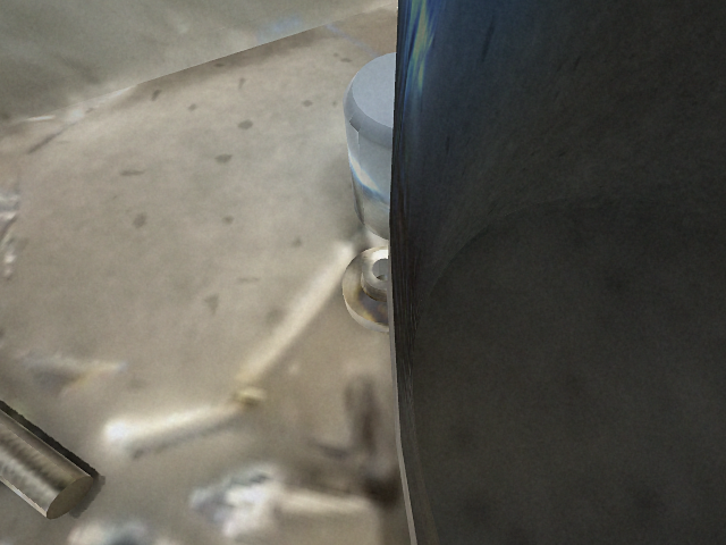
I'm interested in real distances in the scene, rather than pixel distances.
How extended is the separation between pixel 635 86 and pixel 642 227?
8.2 centimetres

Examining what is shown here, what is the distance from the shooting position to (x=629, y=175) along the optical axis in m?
0.148

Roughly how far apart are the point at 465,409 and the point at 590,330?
2.60 inches

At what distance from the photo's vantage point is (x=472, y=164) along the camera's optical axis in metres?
0.095

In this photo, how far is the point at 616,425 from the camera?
0.123m

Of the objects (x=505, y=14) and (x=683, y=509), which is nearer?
(x=505, y=14)

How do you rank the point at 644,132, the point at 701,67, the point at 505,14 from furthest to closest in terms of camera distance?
1. the point at 644,132
2. the point at 701,67
3. the point at 505,14

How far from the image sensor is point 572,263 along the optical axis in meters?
0.156

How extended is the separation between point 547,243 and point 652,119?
0.062 meters

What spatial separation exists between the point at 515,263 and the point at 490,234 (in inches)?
0.77

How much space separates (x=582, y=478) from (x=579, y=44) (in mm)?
141

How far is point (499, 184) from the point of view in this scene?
12.6 centimetres

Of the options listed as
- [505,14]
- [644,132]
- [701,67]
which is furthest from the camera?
[644,132]

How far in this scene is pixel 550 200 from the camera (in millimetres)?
164

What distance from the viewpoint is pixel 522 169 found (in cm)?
12.9

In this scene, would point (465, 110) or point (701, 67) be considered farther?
point (701, 67)

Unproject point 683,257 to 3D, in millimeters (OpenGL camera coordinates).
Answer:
(157, 8, -155)

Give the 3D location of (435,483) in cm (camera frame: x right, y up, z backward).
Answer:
(2.6, -7.5, -11.9)

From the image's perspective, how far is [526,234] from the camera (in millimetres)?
165

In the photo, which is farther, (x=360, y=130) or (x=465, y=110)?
(x=360, y=130)

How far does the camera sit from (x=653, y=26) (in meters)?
0.096

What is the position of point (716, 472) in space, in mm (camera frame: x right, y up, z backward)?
(128, -72, -114)
